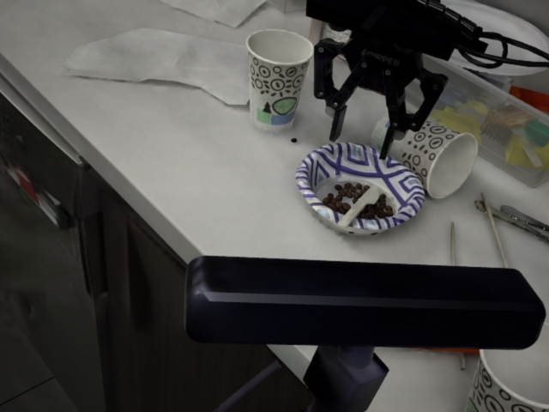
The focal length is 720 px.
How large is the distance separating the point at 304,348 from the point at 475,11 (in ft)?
2.061

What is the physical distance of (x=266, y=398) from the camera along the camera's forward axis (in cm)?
82.2

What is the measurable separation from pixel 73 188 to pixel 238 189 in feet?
0.871

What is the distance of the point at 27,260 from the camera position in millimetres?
1365

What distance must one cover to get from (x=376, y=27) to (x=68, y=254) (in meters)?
0.711

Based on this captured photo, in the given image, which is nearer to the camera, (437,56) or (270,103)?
(437,56)

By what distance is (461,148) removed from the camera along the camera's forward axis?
35.34 inches

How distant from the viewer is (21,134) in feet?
3.456

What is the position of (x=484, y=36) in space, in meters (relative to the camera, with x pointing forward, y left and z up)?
(0.551, -0.163, 0.131)

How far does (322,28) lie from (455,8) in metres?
0.207

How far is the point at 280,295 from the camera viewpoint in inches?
12.66

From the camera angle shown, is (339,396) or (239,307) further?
(339,396)

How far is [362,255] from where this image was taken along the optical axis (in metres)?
0.797

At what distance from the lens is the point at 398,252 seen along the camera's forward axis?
0.806m

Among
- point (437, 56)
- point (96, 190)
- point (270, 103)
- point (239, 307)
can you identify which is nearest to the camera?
point (239, 307)

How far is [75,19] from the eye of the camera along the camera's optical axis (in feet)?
3.750

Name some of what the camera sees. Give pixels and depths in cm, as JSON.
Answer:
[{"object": "flat napkin", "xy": [230, 64], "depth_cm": 107.5}, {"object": "upright paper cup", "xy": [276, 57], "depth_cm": 96.0}, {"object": "patterned paper bowl", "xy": [379, 174], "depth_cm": 88.0}]

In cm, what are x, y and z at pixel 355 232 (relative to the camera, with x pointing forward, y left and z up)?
(81.1, -9.2, -3.0)
